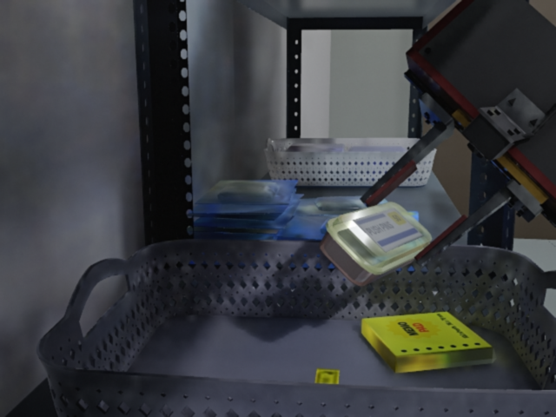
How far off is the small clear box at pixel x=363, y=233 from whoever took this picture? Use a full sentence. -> From where the picture was taken, the small clear box at pixel x=363, y=233 is about 36.8 centimeters away.
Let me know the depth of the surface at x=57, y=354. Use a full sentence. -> The range from the camera to the surface at x=57, y=354 is 36.5 centimeters.
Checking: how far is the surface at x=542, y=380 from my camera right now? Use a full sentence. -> Measured from the camera, the surface at x=542, y=380 is 43.7 centimeters away.
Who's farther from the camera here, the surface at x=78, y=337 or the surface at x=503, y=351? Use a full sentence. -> As for the surface at x=78, y=337 and the surface at x=503, y=351, the farther away is the surface at x=503, y=351.
